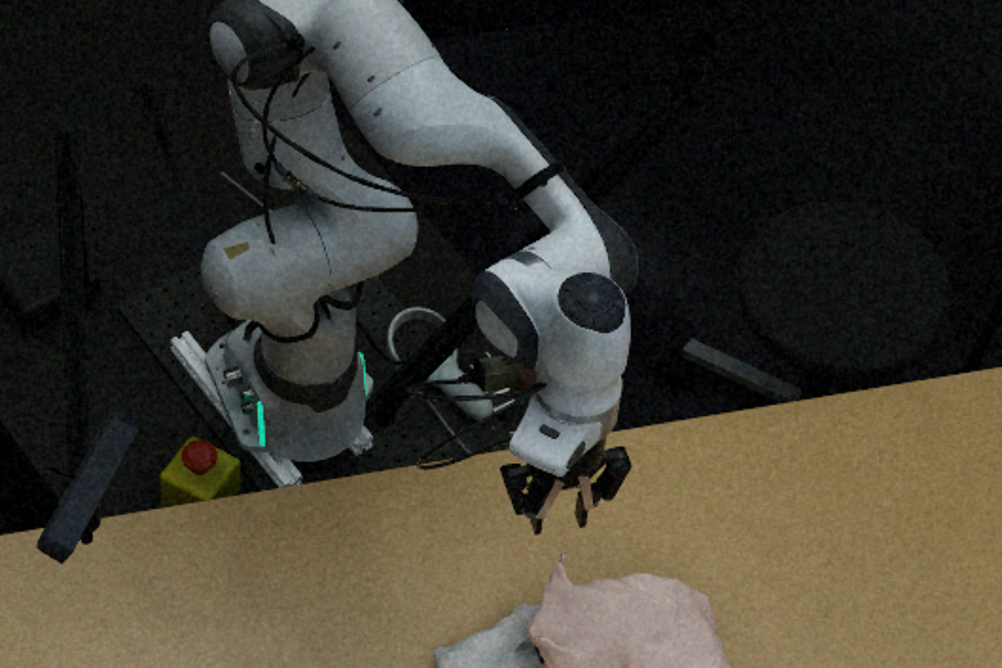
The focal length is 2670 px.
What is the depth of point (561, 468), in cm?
268.5
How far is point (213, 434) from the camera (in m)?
3.321
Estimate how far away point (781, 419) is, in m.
3.318
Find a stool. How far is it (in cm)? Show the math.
Position in the image: (872, 294)
Edges: (738, 267), (881, 378)
Apparent span = √((881 - 738)² + (378 - 267)²) = 181 px
Real span ≈ 28.5 cm
Distance from the camera = focal length · real span / apparent span = 2670 · 28.5 / 181 = 420.4 cm
